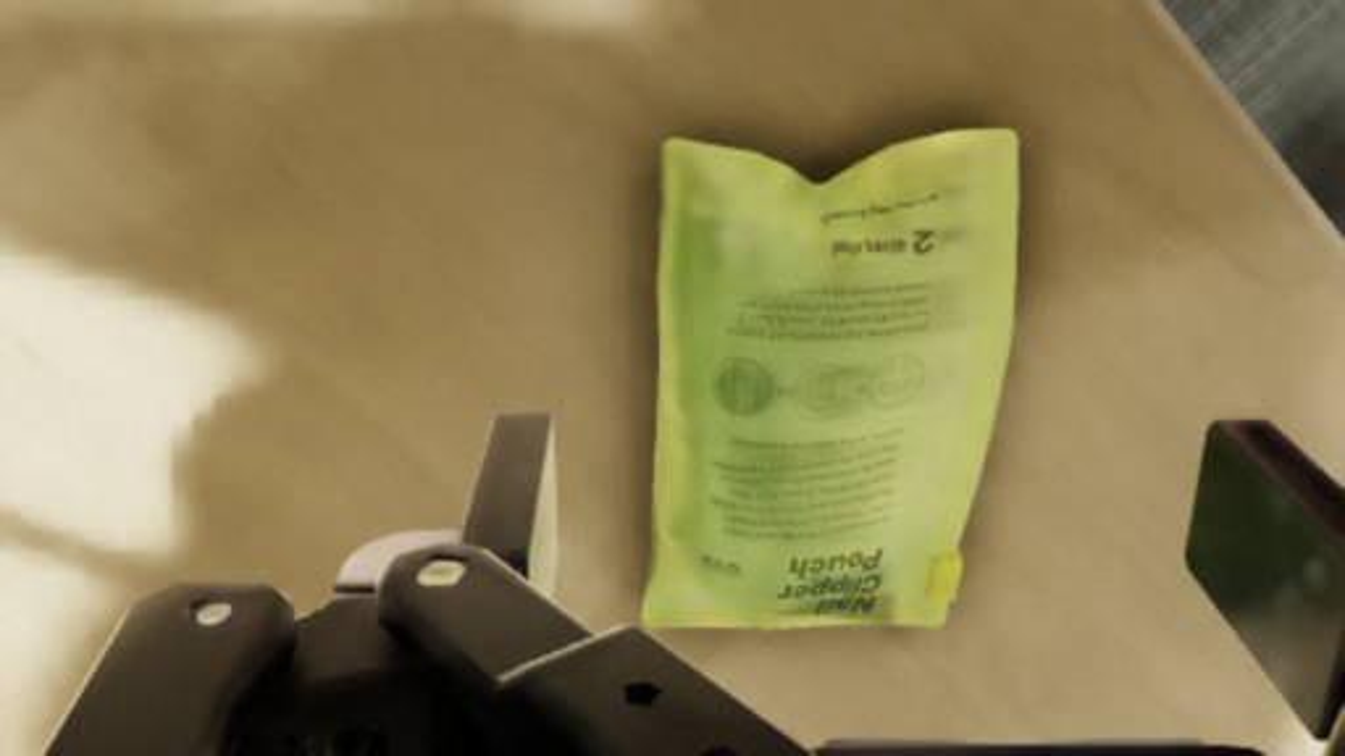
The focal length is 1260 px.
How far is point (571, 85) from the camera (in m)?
0.21
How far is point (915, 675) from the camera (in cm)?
26.0
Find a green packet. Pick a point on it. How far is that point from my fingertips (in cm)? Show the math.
Where the fingertips would meet: pixel (863, 450), depth ≈ 17.1 cm
Green packet: pixel (771, 421), depth ≈ 21.0 cm
Forward = object depth - fingertip depth = 21.0 - 17.1 = 3.9 cm
Right of the fingertips ≈ -1.0 cm
Down from the fingertips ≈ -0.3 cm
Straight-line distance = √(forward² + right² + down²) = √(3.9² + (-1.0)² + (-0.3)²) = 4.0 cm
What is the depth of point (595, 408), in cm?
23.4
